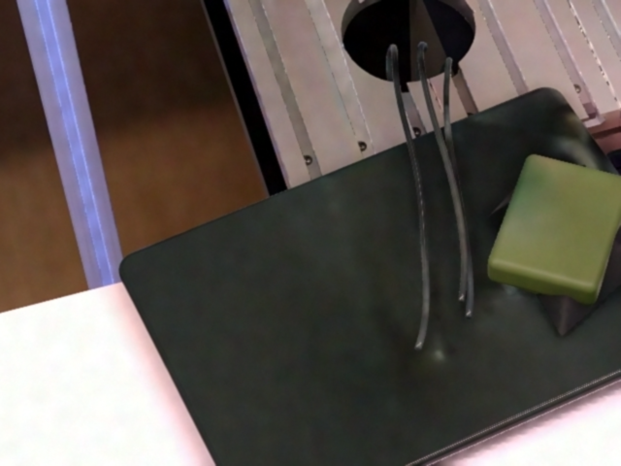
> In terms of depth, which comes first from the camera: pixel 140,91 or pixel 540,329?
Pixel 540,329.
> Tell me the distance from the camera to the olive-green block near 568,217. Answer in feet.
4.5 ft.
> Work out how far pixel 540,124 is from the olive-green block near 568,217. Answer in feet.
0.4 ft.
> Pixel 506,72 — depth? Answer in feet.
4.9 ft.
